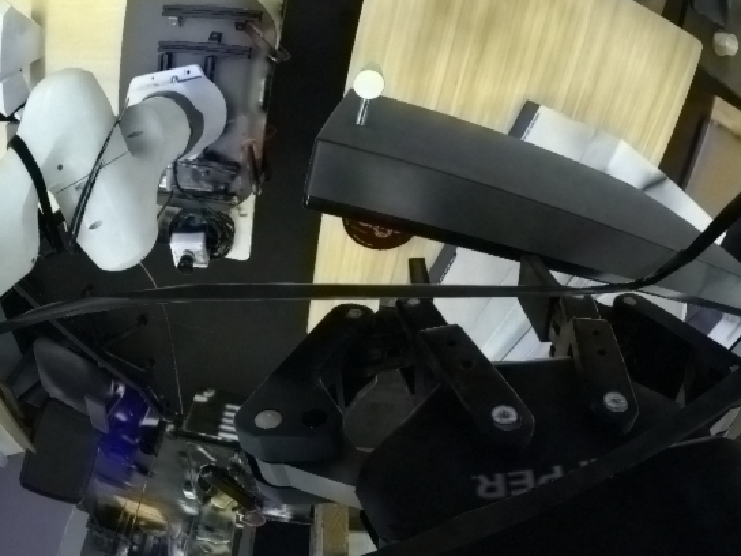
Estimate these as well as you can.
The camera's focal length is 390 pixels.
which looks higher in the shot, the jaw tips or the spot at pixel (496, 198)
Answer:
In the shot, the spot at pixel (496, 198) appears higher than the jaw tips.
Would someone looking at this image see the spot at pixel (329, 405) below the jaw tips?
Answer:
Yes.
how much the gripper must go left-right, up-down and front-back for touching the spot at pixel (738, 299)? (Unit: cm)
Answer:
Move the gripper 22.4 cm right, 3.9 cm down and 2.7 cm forward.
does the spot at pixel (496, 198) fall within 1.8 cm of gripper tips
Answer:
No.
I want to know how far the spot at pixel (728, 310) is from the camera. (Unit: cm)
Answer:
21.3 cm or so.
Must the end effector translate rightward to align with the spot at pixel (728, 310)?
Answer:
Yes.
